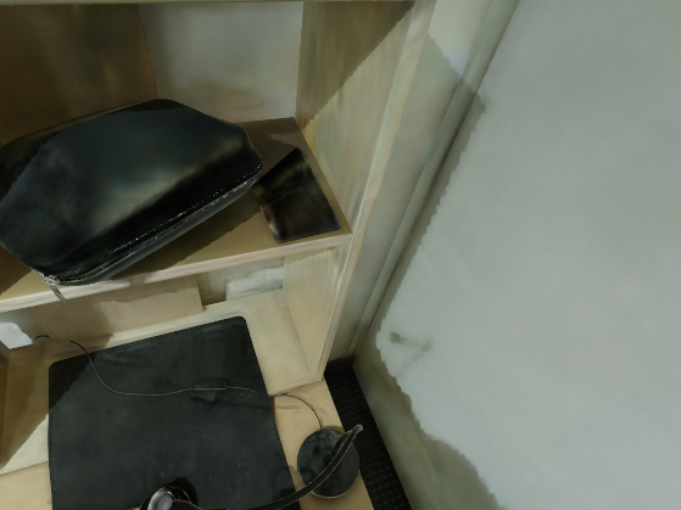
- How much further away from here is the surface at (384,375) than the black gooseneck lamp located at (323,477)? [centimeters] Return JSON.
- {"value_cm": 104.2}
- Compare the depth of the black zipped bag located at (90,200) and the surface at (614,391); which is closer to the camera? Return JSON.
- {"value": "black zipped bag located at (90,200)"}
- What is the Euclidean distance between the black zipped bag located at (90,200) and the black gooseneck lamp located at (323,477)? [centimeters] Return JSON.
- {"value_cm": 32.8}
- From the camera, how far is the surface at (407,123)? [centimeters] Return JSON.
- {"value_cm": 78.6}
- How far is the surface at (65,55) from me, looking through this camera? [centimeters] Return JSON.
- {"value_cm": 43.7}
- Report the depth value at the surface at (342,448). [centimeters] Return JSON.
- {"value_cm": 42.0}
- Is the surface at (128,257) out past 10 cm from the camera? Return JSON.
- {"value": true}
